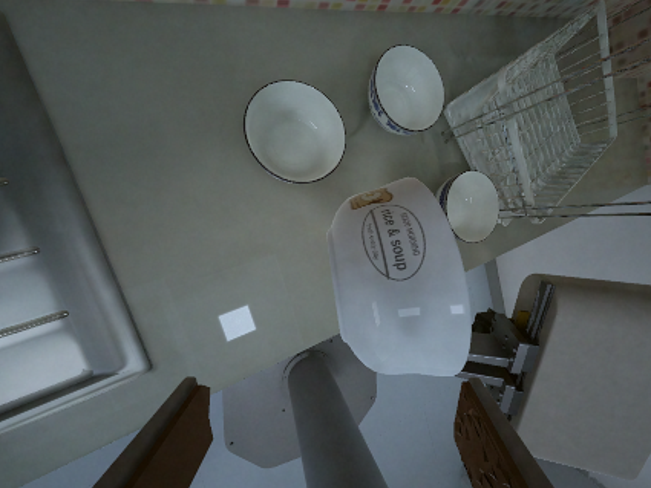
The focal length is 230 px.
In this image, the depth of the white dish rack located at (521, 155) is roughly 38.5 cm.
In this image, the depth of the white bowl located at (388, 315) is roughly 11.6 cm.
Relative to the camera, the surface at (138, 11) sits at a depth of 34.7 cm.
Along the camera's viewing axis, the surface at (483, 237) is 46.5 cm out.
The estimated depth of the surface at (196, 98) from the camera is 37.5 cm.
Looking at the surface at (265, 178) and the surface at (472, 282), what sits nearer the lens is the surface at (265, 178).
